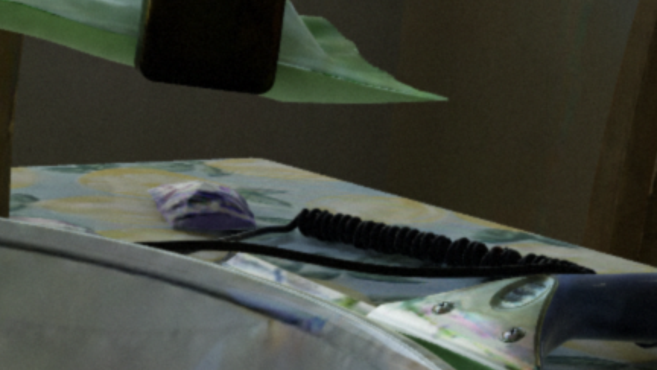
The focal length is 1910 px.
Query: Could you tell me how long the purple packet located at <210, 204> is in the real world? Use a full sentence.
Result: Along its longest axis, the purple packet located at <210, 204> measures 1.7 inches.
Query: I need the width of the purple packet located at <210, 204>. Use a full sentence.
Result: The physical width of the purple packet located at <210, 204> comes out to 0.9 inches.
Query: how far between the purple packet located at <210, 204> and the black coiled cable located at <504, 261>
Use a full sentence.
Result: Measured point to point, the purple packet located at <210, 204> and the black coiled cable located at <504, 261> are 5.5 inches apart.
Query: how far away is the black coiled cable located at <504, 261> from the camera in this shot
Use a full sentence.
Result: The estimated depth of the black coiled cable located at <504, 261> from the camera is 31.9 inches.
